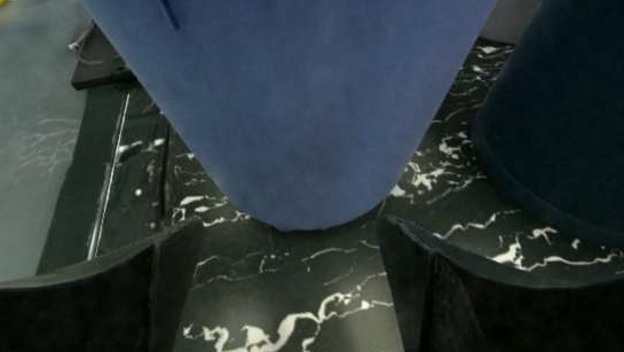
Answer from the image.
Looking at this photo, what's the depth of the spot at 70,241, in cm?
The spot at 70,241 sits 30.0 cm from the camera.
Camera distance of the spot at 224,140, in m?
The estimated depth of the spot at 224,140 from the camera is 0.155 m.
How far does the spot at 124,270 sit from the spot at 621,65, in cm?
The distance separating the spot at 621,65 and the spot at 124,270 is roughly 27.9 cm.
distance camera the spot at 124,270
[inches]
The camera sees the spot at 124,270 at a depth of 3.4 in.
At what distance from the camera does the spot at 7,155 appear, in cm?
From where the picture was taken, the spot at 7,155 is about 37.2 cm away.
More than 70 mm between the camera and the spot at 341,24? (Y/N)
Y
